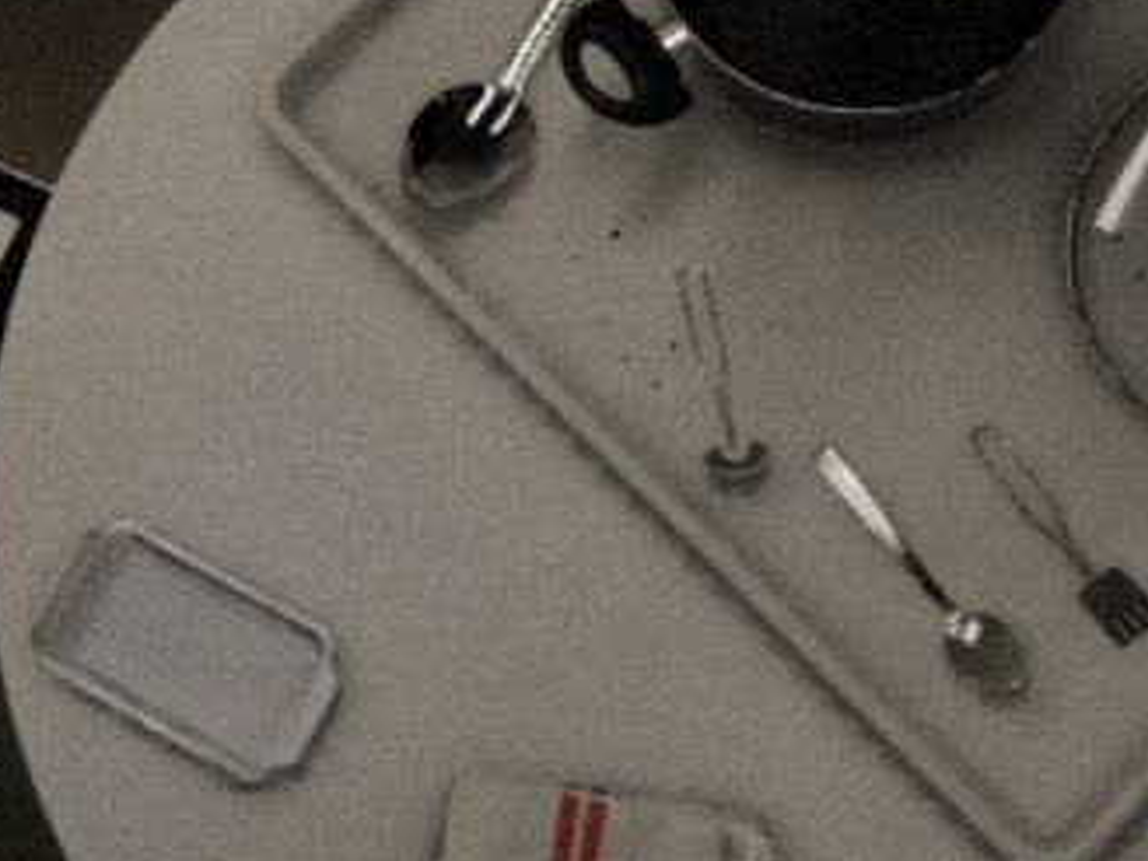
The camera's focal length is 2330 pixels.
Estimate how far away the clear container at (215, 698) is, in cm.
130.5
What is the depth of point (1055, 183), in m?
1.340
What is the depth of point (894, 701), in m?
1.277
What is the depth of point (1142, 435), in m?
1.294
